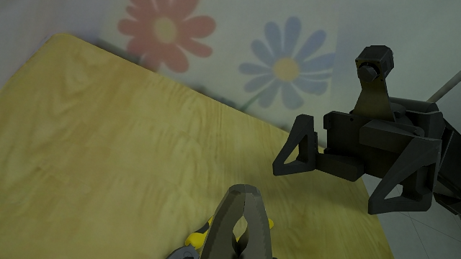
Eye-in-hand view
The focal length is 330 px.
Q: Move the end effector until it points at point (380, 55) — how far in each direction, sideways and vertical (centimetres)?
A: right 13.9 centimeters; up 3.0 centimeters
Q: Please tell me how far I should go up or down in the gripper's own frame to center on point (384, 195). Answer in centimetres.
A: down 6.8 centimeters
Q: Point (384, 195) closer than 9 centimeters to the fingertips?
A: no
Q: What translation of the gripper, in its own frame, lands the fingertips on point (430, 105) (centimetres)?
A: right 22.4 centimeters; down 3.4 centimeters; forward 27.8 centimeters
